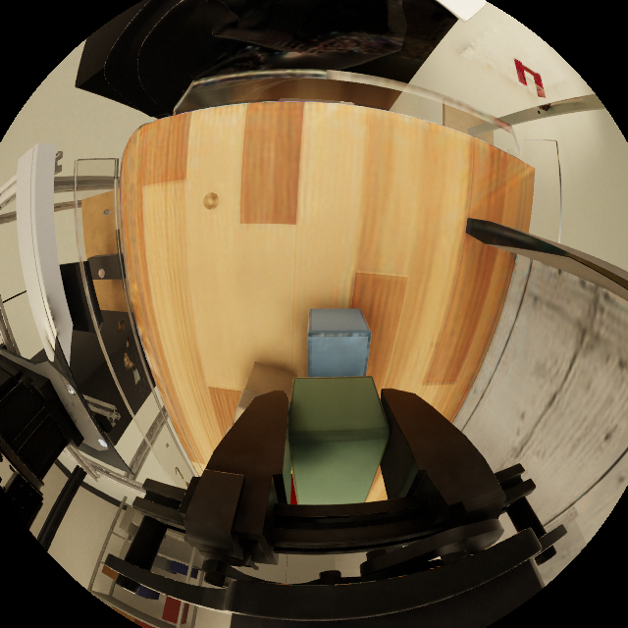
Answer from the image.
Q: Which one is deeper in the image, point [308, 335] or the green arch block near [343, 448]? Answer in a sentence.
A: Depth comparison of the green arch block near [343, 448] and point [308, 335]: the farther is point [308, 335].
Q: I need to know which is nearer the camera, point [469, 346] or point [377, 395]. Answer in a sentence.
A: In the comparison between point [469, 346] and point [377, 395], the closer to the camera is point [377, 395].
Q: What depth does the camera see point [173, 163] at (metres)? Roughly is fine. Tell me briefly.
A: Judging by eye, point [173, 163] is 0.10 meters from the camera.
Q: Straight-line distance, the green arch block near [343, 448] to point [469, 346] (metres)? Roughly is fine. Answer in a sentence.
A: From the green arch block near [343, 448] to point [469, 346] it is 0.13 meters.
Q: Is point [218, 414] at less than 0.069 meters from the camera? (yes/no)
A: no
